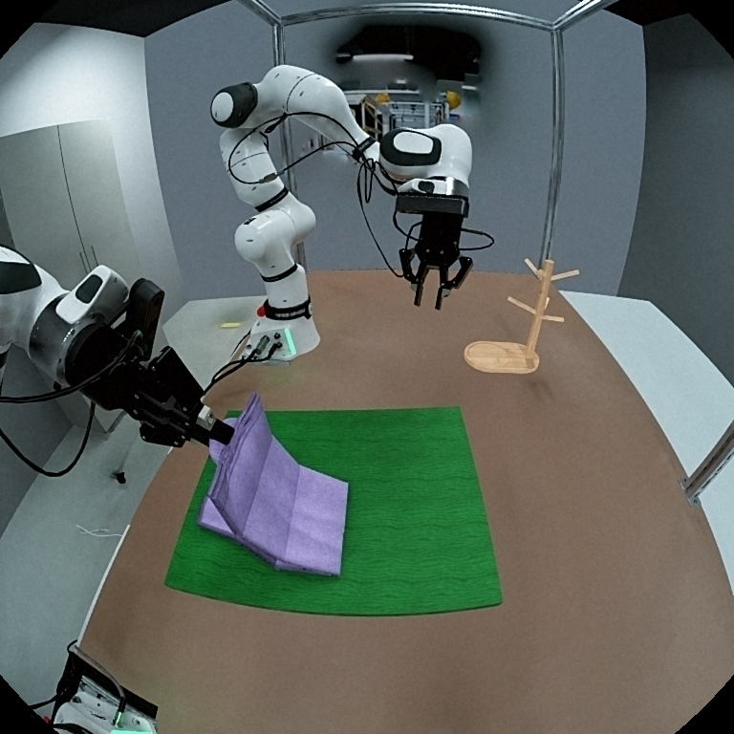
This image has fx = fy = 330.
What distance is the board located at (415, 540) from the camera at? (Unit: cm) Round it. 40 centimeters.
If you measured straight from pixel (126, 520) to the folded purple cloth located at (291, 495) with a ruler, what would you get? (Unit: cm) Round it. 148 centimeters.
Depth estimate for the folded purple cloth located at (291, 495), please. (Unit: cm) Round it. 40 centimeters.
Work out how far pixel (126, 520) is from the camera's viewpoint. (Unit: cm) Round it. 120 centimeters.
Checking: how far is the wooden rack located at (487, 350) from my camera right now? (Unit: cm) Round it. 89 centimeters.
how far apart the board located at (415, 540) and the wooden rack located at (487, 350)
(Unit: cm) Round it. 63 centimeters.
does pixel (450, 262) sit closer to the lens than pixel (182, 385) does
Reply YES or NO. NO.
